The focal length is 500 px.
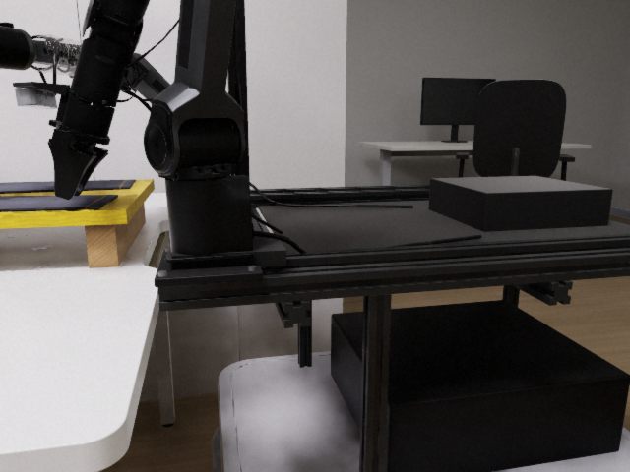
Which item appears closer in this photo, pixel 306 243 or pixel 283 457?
pixel 306 243

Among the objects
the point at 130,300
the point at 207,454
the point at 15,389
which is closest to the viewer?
the point at 15,389

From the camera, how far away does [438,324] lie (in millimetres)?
1120

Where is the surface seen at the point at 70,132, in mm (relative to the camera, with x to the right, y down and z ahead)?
(-296, -126, 607)

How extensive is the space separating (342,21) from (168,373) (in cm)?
121.7

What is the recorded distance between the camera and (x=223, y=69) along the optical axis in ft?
1.676

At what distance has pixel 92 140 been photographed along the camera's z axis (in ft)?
2.077

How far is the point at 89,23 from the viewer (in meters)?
0.606

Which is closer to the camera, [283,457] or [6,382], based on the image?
[6,382]

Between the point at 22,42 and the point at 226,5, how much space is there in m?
0.400

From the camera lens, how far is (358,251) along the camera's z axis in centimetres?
66.8

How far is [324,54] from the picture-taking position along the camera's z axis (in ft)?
5.271

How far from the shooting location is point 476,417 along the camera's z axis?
849mm

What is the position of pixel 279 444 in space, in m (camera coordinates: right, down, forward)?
(-0.069, 0.400, 0.960)

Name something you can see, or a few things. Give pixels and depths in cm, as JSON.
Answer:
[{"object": "trousers", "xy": [86, 201], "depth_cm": 72.8}, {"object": "yellow wooden platform", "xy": [112, 246], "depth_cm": 71.2}]

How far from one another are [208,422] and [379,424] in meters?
0.964

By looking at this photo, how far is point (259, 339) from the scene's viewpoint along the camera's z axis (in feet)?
5.612

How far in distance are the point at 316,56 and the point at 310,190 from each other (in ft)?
1.892
